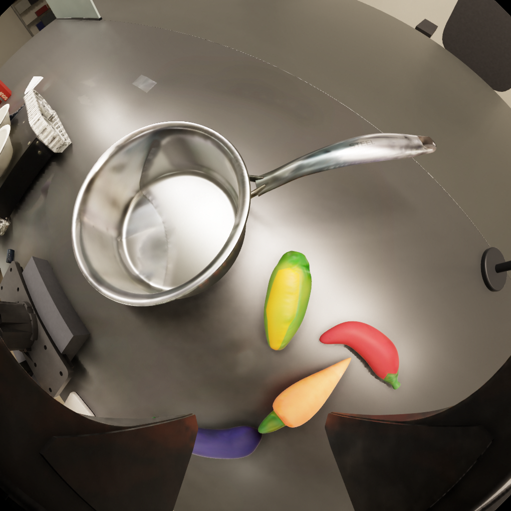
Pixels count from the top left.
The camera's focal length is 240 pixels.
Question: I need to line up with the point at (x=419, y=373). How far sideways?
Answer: Right by 20.1 cm.

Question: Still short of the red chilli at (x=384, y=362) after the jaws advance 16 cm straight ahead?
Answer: Nope.

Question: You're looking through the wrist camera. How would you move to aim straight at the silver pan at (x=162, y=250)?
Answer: Left by 11.0 cm and up by 5.6 cm.

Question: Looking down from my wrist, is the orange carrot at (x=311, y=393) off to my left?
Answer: Nope.

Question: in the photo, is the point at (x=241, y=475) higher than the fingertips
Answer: Nope.

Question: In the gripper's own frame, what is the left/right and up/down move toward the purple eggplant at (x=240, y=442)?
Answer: Left by 1.8 cm and down by 12.3 cm.

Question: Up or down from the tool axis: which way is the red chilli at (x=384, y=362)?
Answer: Down.

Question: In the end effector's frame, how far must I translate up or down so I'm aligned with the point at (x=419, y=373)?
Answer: Down by 8.8 cm.

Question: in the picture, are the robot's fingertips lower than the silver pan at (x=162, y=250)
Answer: Yep.

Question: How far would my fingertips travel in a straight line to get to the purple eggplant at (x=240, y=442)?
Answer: About 14.5 cm.

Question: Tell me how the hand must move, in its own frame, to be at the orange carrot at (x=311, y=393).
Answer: Right by 5.0 cm, down by 6.8 cm and forward by 9.2 cm.

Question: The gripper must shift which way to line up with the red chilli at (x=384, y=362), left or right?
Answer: Right.

